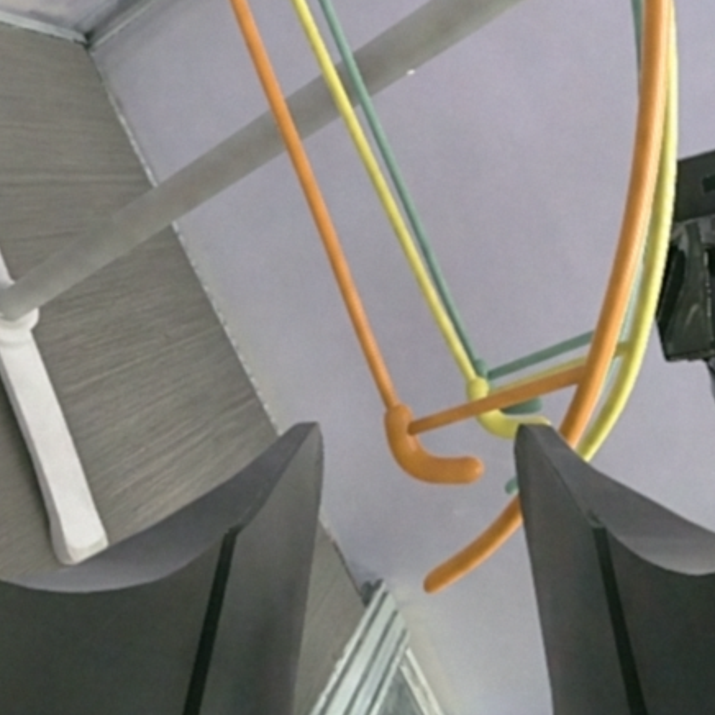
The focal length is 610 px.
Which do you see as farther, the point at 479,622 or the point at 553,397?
the point at 479,622

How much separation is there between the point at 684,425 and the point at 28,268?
0.624 meters

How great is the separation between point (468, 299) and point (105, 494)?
390 millimetres

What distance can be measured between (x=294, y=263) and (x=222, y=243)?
9.4 centimetres

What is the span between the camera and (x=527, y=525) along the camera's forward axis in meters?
0.135

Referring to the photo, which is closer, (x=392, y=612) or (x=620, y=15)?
(x=620, y=15)

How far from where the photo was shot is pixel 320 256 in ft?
2.283

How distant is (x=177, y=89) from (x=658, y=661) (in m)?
0.754

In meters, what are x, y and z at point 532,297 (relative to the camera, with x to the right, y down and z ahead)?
(0.184, -0.062, 0.622)

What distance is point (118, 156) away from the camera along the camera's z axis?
65.3 centimetres

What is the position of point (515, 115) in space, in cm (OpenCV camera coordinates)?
(15.5, -23.4, 58.1)

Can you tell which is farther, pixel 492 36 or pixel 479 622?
pixel 479 622

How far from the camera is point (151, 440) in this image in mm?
555

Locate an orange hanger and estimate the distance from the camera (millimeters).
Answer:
[643, 184], 138 millimeters

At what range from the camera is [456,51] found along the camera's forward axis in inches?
23.02

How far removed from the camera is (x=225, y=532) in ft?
0.277

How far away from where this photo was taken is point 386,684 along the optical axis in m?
0.716

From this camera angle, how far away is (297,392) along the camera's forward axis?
75.8 cm
